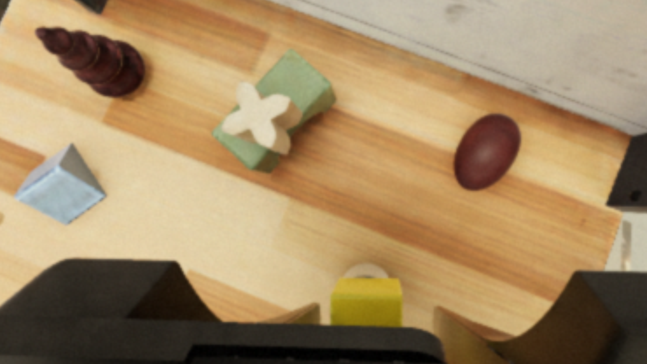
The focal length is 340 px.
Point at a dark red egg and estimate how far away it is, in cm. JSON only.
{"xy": [481, 165], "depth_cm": 18.3}
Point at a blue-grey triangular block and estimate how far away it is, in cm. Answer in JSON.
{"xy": [60, 189], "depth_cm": 18.8}
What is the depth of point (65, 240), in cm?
19.9
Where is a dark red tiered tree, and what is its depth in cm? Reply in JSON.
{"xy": [114, 72], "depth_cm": 18.5}
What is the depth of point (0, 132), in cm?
20.5
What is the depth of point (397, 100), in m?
0.202
